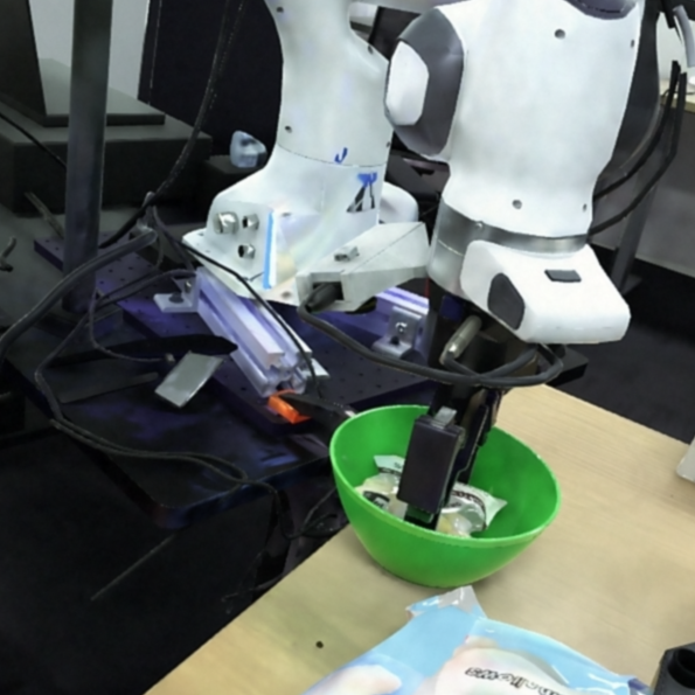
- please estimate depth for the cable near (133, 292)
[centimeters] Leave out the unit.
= 83.1
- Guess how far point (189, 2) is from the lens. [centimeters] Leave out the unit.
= 210.4
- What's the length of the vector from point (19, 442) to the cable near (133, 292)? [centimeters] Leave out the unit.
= 109.7
